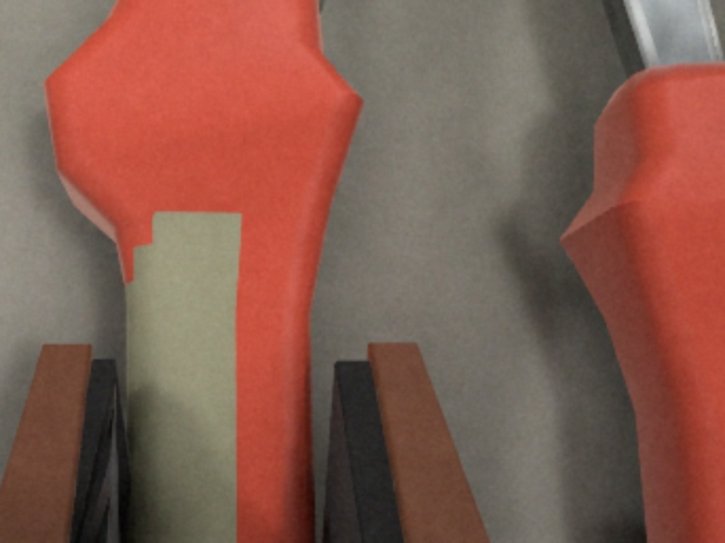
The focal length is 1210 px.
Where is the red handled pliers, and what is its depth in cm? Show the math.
Location: (237, 94)
Edge pixels: (44, 99), (354, 128)
Apparent size = sqrt((354 - 44)^2 + (128 - 99)^2) = 311 px
True size ≈ 2.9 cm
Distance = focal length * true size / apparent size = 1210 * 2.9 / 311 = 11.3 cm
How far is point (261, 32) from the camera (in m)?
0.117
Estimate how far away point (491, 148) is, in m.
0.145
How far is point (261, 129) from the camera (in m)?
0.113
